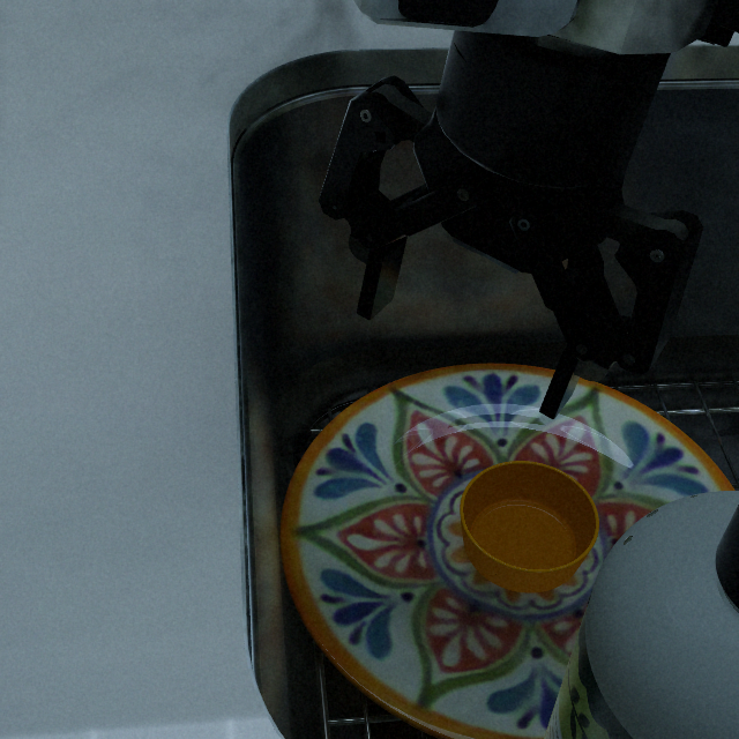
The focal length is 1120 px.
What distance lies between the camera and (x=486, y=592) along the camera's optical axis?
1.979 ft

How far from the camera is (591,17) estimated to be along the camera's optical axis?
0.339 meters

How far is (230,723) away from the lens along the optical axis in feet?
1.054

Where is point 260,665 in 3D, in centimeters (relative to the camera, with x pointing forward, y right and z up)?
(36.1, -3.5, -9.5)

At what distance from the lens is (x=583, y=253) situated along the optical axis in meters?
0.448

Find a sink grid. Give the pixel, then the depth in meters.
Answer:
(694, 383), 0.736 meters

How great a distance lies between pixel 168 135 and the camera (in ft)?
1.728

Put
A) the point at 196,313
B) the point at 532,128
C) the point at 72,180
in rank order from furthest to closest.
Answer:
the point at 72,180, the point at 196,313, the point at 532,128

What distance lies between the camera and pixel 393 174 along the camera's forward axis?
0.640m

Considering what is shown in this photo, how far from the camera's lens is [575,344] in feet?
1.448

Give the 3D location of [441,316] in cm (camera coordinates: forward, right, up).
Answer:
(71.4, 4.6, 3.3)

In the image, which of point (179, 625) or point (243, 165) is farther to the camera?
point (243, 165)

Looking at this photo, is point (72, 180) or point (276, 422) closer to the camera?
point (72, 180)

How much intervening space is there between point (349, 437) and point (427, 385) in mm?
66

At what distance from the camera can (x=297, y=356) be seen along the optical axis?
0.696m

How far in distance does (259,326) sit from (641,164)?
0.791 feet

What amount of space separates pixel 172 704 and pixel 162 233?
0.715ft

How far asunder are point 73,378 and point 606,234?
0.668 ft
